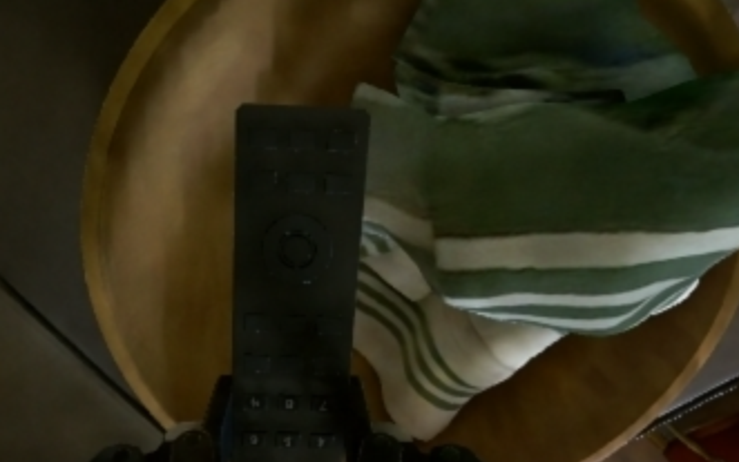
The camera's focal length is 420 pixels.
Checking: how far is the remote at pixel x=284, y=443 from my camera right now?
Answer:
roughly 0.146 m
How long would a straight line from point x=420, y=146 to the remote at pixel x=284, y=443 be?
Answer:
roughly 0.136 m
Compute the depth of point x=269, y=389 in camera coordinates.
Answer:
roughly 0.143 m
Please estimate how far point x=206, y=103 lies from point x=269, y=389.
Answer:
roughly 0.141 m
